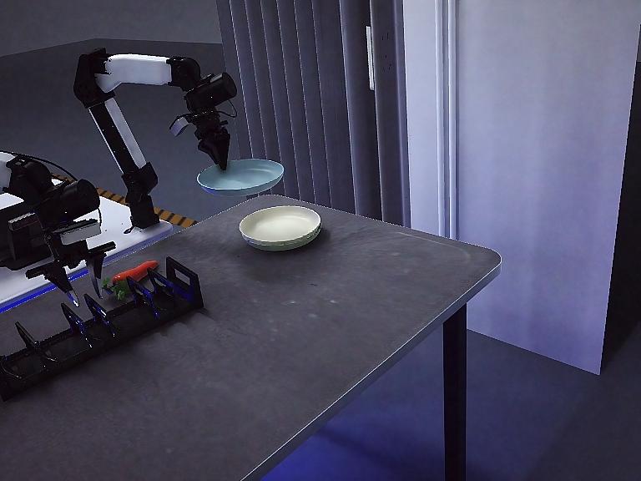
In camera coordinates, the blue plate seen at <267, 175> has a depth of 1.49 metres.
From the camera's viewpoint, the farther of the spot at pixel <513, 396> and the black plate rack seen at <99, 336> is the spot at pixel <513, 396>.
The green plate seen at <288, 246> is at a depth of 1.46 metres.
Compared with the beige plate seen at <274, 220>, the spot at pixel <514, 129> is farther from the lens by 0.38 metres.
The distance from the camera to the spot at pixel <364, 307> comes out to 1.23 metres.
